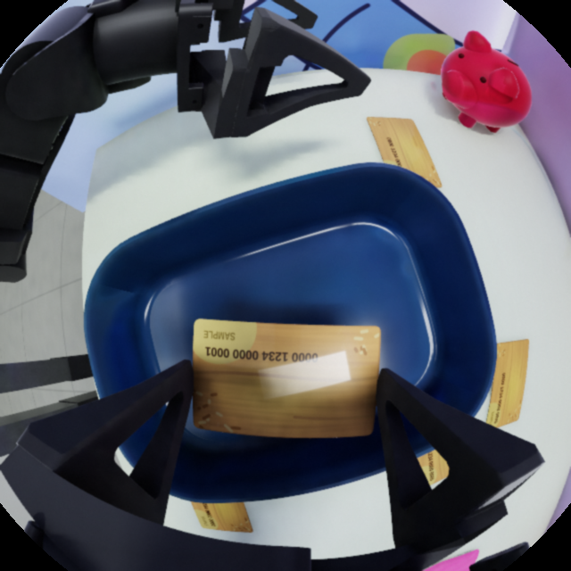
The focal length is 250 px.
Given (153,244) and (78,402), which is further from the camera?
(78,402)

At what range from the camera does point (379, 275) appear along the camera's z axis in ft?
0.58

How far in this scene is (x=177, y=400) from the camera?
0.09 meters

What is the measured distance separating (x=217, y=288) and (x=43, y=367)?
415 mm

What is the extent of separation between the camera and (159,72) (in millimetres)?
89

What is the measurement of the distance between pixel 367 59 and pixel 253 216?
0.865 ft

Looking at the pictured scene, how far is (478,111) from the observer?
154 mm

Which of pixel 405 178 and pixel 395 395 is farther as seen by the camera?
pixel 405 178

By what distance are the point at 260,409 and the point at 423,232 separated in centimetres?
15.3

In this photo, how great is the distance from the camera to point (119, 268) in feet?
0.47

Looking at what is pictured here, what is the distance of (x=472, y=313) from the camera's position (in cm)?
12.4

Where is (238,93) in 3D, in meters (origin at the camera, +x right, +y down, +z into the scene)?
(-0.020, -0.080, 0.080)

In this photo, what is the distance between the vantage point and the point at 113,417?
0.05 m

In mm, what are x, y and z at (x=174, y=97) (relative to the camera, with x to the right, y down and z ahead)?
(-128, -217, 207)

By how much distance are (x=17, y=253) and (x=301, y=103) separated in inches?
13.12

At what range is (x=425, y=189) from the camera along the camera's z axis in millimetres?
127
